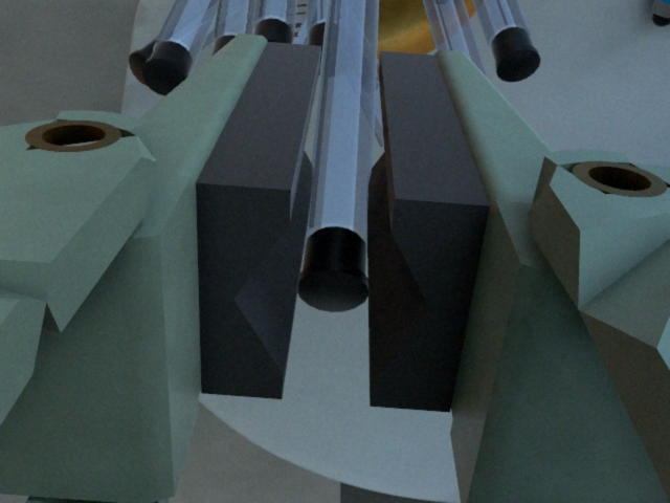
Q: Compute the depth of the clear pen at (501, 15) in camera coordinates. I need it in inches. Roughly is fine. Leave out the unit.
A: 6
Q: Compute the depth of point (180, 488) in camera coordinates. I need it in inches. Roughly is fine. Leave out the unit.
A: 57
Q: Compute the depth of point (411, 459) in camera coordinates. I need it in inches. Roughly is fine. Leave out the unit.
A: 21
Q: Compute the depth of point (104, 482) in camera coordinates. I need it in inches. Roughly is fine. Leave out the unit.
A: 2
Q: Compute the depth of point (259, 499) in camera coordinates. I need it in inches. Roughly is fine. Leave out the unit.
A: 58
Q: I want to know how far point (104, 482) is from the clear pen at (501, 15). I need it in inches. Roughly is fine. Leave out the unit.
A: 5
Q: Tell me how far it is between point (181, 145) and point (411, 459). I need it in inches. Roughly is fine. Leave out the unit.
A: 20
